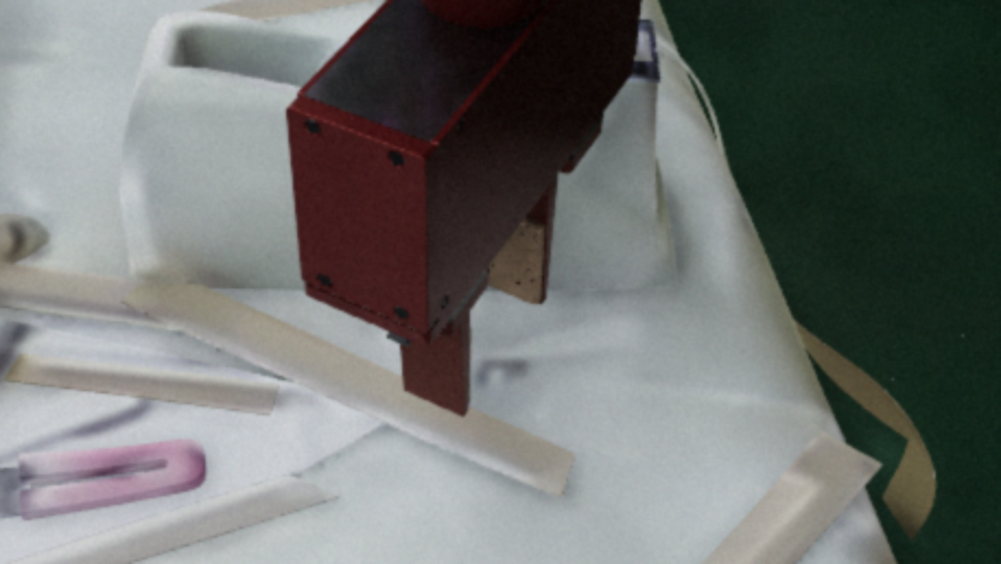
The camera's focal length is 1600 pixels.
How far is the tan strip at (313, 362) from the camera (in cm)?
66.0
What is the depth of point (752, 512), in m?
0.570
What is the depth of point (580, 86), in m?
0.493
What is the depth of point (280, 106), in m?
0.615
